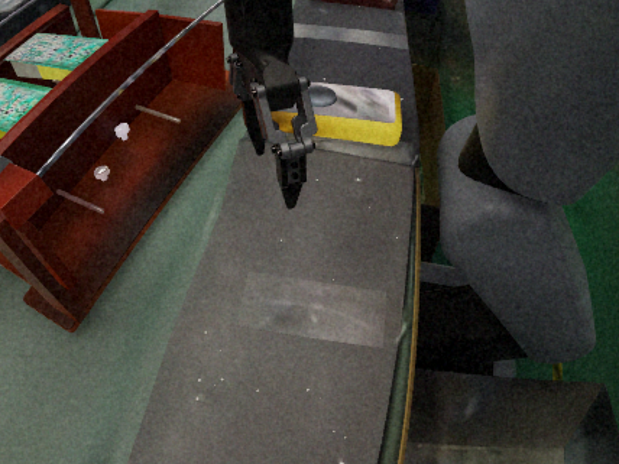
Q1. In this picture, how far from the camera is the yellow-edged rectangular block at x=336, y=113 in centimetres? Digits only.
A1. 49.1

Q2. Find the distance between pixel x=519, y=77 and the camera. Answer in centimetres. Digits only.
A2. 26.8

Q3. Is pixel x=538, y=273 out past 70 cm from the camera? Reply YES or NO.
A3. NO

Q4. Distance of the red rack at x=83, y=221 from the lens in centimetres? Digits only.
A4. 42.0

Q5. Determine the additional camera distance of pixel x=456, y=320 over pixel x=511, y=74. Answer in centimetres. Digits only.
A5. 49.7

